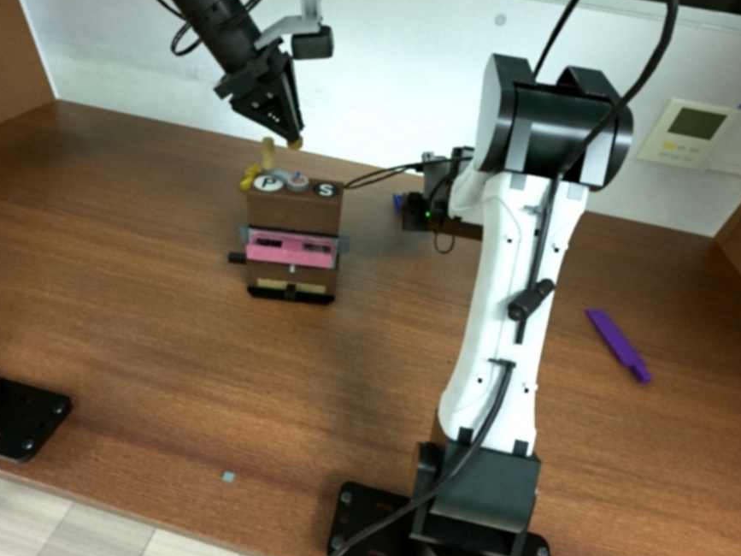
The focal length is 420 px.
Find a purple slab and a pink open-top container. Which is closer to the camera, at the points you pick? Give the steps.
Purple slab: at (596, 317), depth ≈ 67.6 cm
Pink open-top container: at (285, 254), depth ≈ 55.4 cm
Depths: 55.4 < 67.6
Closer to the camera: pink open-top container
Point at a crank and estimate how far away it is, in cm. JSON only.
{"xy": [268, 144], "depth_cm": 54.5}
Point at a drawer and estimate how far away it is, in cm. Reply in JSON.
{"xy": [287, 286], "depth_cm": 62.8}
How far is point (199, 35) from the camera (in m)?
0.421
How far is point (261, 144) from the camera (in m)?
1.018
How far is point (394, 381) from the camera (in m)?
0.546
